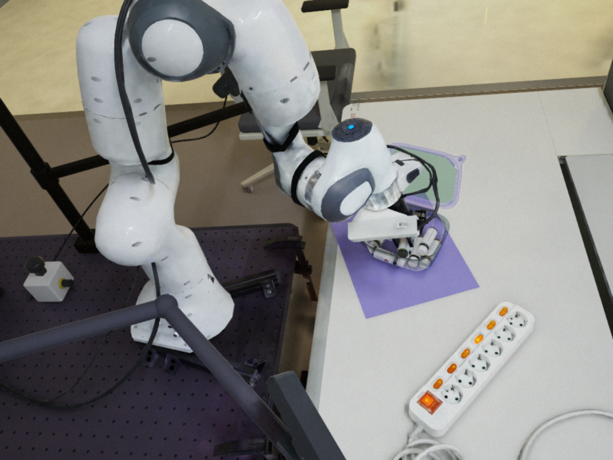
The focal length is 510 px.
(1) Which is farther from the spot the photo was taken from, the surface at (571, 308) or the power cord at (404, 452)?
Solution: My answer is the surface at (571, 308).
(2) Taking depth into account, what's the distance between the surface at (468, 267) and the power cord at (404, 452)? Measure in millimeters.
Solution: About 454 millimetres apart.
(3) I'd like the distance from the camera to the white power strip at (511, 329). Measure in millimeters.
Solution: I'd estimate 1009 millimetres.
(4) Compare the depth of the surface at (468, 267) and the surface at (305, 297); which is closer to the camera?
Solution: The surface at (468, 267) is nearer.
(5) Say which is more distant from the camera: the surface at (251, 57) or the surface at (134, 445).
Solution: It would be the surface at (134, 445).
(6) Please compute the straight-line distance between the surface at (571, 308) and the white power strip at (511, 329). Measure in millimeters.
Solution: Approximately 153 millimetres.
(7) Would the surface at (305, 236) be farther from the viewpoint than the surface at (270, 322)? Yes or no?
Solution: Yes
